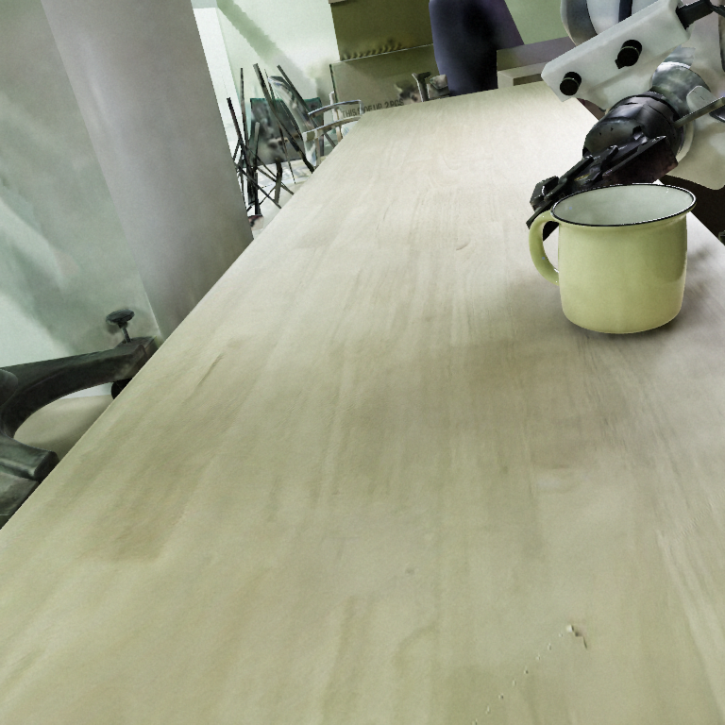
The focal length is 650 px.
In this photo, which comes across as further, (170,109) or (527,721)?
(170,109)

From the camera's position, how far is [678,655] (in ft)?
0.813

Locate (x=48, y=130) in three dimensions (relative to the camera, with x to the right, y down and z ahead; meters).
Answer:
(-0.830, -0.612, 1.708)

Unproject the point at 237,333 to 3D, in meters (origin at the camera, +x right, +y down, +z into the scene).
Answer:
(-0.116, -0.027, 0.598)

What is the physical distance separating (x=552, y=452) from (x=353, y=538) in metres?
0.124

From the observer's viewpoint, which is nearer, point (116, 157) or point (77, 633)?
point (77, 633)

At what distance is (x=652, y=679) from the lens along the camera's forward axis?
242mm

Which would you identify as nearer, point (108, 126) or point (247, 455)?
point (247, 455)

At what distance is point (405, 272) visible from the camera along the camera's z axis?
0.658 metres

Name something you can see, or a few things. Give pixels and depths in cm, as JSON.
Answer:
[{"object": "yellow enamel cup", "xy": [609, 269], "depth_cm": 44.1}]

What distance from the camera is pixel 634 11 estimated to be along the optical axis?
607 millimetres

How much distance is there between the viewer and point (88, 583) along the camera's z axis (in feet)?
1.120

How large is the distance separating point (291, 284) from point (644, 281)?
365mm

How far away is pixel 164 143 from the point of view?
6.941 feet

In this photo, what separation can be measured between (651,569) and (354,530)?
0.143 metres

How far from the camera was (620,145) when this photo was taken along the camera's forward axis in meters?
0.578

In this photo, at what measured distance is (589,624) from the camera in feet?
0.875

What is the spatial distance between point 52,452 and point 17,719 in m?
1.256
